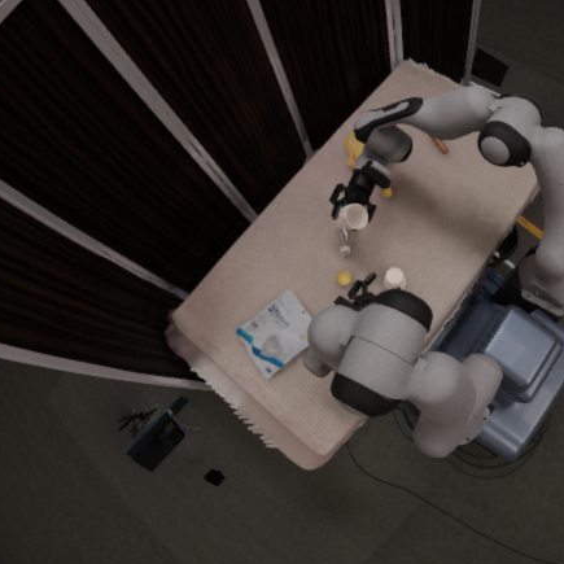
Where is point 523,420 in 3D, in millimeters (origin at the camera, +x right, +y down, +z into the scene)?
(910, 555, 1355)

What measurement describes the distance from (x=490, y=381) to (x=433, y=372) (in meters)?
0.276

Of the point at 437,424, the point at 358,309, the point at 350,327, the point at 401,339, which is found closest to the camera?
the point at 401,339

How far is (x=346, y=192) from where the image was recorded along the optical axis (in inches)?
45.99

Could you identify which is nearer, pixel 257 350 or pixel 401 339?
pixel 401 339

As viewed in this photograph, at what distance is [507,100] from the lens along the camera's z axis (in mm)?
768

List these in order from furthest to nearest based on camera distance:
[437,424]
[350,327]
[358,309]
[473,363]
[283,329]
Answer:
[283,329] → [358,309] → [473,363] → [437,424] → [350,327]

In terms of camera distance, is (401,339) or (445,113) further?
(445,113)

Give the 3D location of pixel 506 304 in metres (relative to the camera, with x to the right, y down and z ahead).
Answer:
(0.814, 0.093, 1.366)

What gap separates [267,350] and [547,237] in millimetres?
874

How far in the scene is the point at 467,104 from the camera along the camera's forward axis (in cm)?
78.2

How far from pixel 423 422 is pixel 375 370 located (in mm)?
292

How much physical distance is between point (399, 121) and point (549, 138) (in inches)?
14.95

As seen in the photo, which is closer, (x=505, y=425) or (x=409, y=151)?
(x=409, y=151)

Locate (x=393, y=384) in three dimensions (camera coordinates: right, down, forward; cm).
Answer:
(16.6, 15.7, 60.3)

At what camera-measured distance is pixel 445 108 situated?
0.836 metres

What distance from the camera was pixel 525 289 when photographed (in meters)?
1.137

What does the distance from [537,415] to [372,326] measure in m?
1.191

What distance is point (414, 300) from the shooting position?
0.624 meters

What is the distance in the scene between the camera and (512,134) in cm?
70.8

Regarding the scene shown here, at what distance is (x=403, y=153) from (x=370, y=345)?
68.5 centimetres

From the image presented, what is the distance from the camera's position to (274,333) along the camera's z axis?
1314mm

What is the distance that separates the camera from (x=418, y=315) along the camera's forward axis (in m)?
0.616
